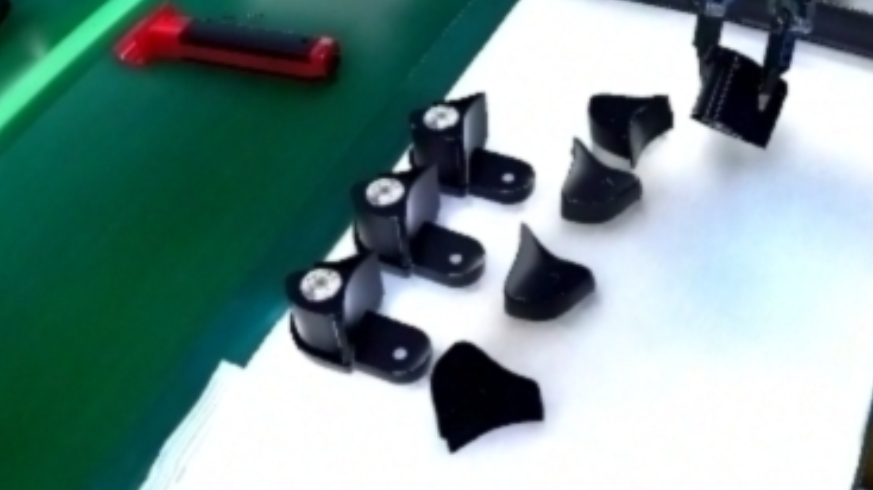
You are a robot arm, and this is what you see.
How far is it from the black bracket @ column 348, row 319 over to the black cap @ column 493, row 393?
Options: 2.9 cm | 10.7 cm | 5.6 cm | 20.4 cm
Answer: 10.7 cm
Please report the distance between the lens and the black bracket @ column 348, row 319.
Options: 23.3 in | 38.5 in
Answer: 23.3 in
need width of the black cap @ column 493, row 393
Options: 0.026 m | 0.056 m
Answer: 0.056 m
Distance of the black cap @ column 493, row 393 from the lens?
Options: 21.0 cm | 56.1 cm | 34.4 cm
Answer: 56.1 cm
